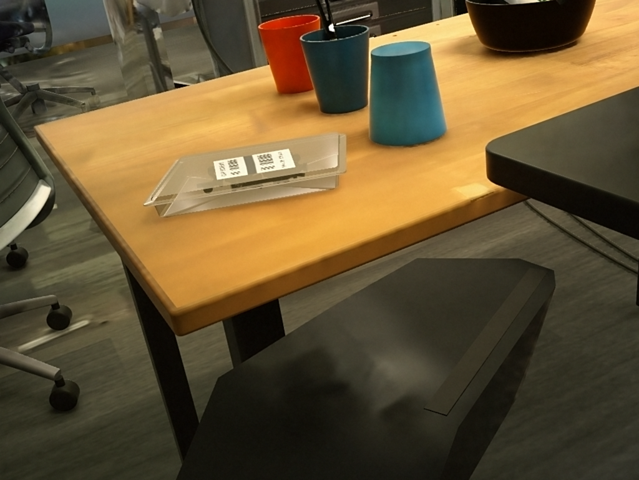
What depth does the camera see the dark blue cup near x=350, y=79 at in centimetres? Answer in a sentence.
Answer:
The camera is 79.4 cm from the dark blue cup near x=350, y=79.
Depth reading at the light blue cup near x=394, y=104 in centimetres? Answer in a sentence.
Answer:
I'd say 68.0 cm.
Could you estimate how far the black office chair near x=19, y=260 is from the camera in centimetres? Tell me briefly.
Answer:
Somewhere near 233.7 cm.
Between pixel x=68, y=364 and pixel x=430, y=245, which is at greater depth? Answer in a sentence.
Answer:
Pixel x=430, y=245 is more distant.
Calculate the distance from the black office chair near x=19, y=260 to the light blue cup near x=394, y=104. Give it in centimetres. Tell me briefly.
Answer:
Roughly 196.2 cm in a straight line.
